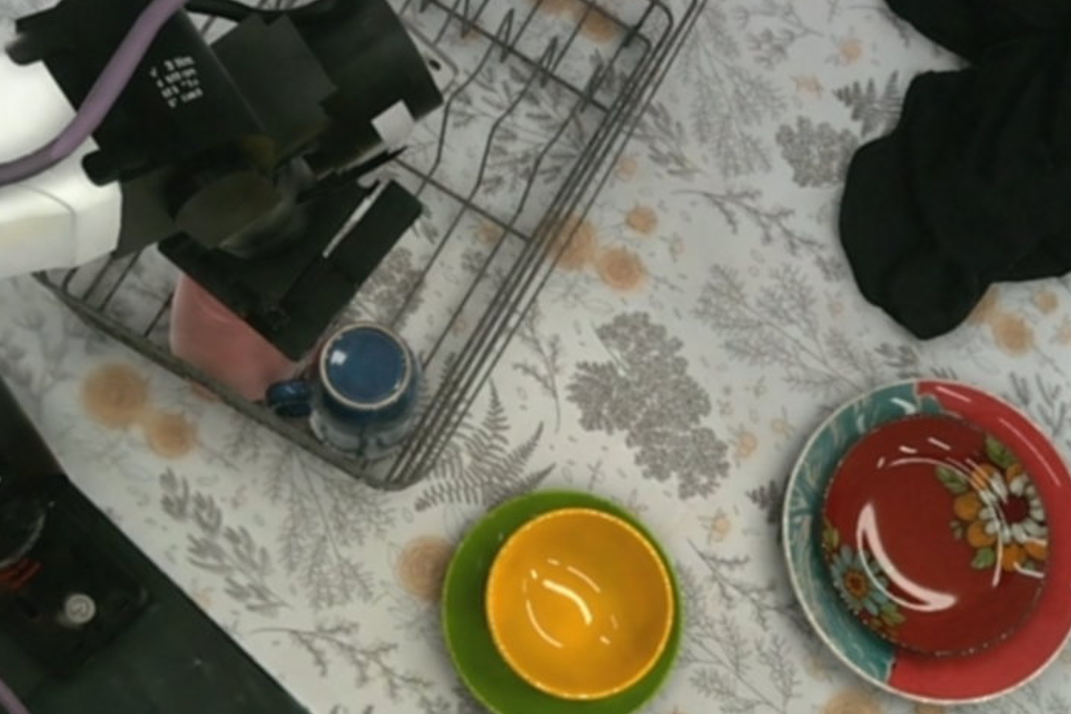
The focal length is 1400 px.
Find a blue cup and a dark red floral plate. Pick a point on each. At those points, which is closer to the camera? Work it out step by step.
Blue cup: pixel (361, 367), depth ≈ 77.1 cm
Dark red floral plate: pixel (905, 532), depth ≈ 91.6 cm
Compare the depths: 77.1 < 91.6
Closer to the camera: blue cup
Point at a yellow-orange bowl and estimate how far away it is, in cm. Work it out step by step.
Pixel: (563, 631)
Opposite edges: (511, 536), (647, 672)
Span in pixels = √((647 − 511)² + (672 − 536)²) = 192 px
Actual span ≈ 11.1 cm
Distance from the camera = focal length × actual span / span in pixels = 1400 × 11.1 / 192 = 80.9 cm
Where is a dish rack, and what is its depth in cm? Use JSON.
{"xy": [161, 358], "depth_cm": 80.2}
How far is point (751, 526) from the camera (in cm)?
91.5
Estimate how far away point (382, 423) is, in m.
0.779
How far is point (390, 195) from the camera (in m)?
0.679
